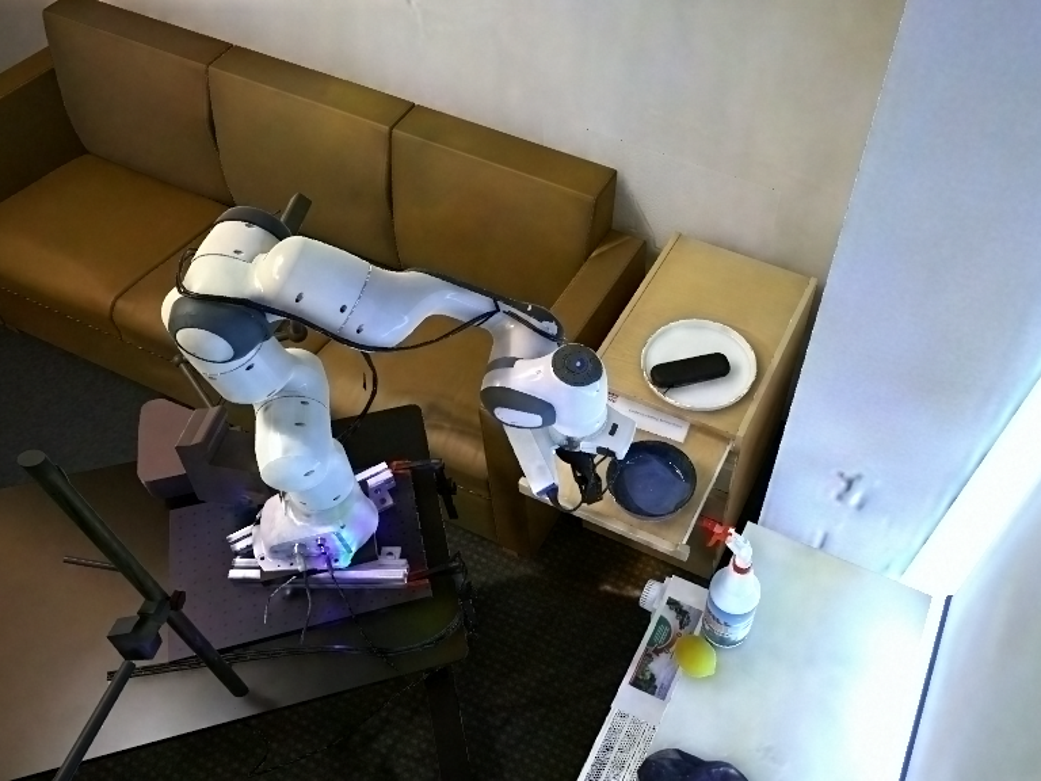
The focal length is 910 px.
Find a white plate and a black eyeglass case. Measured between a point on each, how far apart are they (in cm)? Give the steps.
White plate: pixel (691, 332), depth: about 216.4 cm
Black eyeglass case: pixel (716, 368), depth: about 205.4 cm
Gap in the image plane: about 10.0 cm
Depth gap = 216.4 - 205.4 = 11.0 cm
Total distance = sqrt(gap in the image plane^2 + depth gap^2) = sqrt(10.0^2 + 11.0^2) = 14.9 cm
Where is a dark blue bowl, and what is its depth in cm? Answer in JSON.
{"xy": [654, 475], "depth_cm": 194.5}
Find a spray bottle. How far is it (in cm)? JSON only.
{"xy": [724, 602], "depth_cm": 152.0}
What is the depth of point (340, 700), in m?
2.319
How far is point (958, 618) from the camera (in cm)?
152.9
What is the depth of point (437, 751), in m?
2.179
